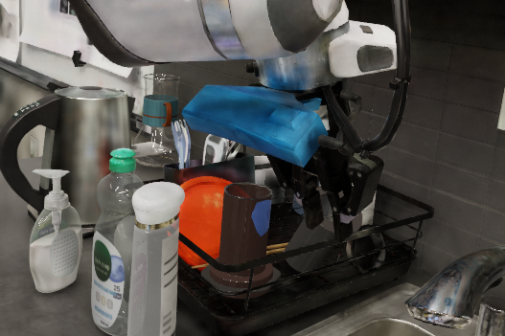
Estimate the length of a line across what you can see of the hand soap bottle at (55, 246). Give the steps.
True span ≈ 17.1 cm
Opposite edges: (54, 291), (58, 169)
Apparent span = √((58 − 54)² + (291 − 169)²) = 122 px
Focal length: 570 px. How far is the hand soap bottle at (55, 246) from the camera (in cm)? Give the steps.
Depth = focal length × true span ÷ apparent span = 570 × 17.1 ÷ 122 = 79.9 cm
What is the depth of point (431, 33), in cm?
92.1
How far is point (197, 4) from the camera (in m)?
0.36
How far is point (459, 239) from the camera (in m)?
0.91
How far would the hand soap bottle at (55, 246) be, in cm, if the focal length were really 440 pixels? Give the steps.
Depth = focal length × true span ÷ apparent span = 440 × 17.1 ÷ 122 = 61.7 cm
